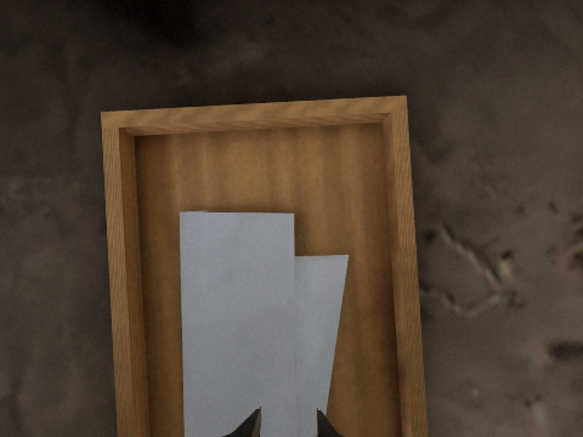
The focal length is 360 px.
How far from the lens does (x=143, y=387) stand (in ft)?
0.613

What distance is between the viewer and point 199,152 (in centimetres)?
19.2

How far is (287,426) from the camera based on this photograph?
0.186 m

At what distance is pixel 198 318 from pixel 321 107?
125 millimetres

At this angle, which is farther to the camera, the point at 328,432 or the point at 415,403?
the point at 415,403

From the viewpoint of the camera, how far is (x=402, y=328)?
17.6cm

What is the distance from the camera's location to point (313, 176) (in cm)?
19.1

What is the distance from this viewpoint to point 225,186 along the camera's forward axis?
0.192 meters

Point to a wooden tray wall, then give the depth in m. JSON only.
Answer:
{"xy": [232, 121], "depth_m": 0.176}

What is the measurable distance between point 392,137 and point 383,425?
0.151 metres

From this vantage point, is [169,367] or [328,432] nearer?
[328,432]

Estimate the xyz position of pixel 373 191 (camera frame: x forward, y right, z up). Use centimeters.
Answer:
(19.0, 4.4, 1.5)

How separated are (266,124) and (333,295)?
9.6cm

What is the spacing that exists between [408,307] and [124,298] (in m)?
0.138

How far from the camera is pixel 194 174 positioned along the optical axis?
192 mm

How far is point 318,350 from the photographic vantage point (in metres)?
0.188

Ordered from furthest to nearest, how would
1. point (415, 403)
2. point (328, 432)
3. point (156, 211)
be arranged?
point (156, 211), point (415, 403), point (328, 432)

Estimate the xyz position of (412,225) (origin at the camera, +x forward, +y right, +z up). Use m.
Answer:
(0.173, 0.059, -0.003)
